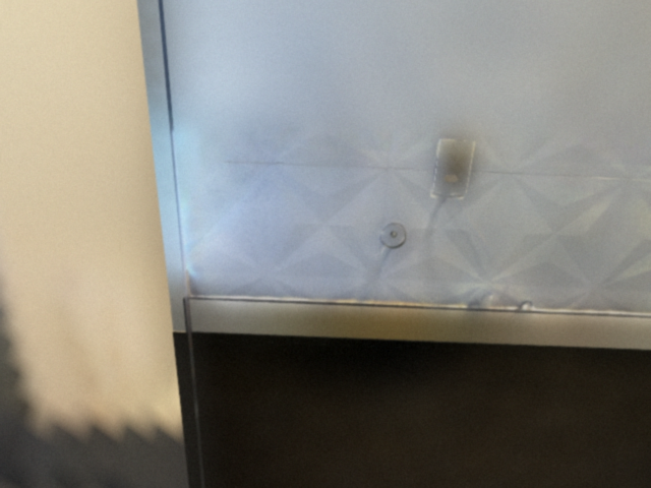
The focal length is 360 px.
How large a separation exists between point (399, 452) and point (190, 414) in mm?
637

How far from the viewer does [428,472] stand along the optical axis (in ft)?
3.70

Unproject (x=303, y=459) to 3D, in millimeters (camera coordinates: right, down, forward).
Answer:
(-67, 663, 1111)

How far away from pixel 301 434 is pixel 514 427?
63.1 cm

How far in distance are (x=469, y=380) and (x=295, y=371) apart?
49.0 cm

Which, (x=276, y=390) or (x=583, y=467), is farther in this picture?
(x=583, y=467)

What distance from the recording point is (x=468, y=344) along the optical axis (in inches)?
38.45

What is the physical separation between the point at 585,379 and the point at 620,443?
0.929 feet

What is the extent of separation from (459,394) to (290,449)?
1.744 ft

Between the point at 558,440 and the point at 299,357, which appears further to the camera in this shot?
the point at 558,440

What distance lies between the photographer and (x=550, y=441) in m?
1.08

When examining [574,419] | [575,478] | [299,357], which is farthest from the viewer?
[575,478]

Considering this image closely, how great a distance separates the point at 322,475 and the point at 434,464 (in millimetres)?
350

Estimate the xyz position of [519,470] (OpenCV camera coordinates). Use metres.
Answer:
(0.603, 0.704, 1.122)

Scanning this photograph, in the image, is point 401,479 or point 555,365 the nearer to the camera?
point 555,365

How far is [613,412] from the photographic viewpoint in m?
1.05

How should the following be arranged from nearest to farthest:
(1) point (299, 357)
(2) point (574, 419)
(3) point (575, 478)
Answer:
(1) point (299, 357) < (2) point (574, 419) < (3) point (575, 478)

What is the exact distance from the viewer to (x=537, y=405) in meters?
1.04

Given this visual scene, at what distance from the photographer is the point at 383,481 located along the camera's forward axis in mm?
1140

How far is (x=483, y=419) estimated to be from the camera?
105.9cm

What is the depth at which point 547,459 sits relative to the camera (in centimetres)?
110.7

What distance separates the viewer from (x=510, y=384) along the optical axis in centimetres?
101.9

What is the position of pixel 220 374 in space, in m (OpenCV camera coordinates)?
(-0.295, 0.367, 1.012)
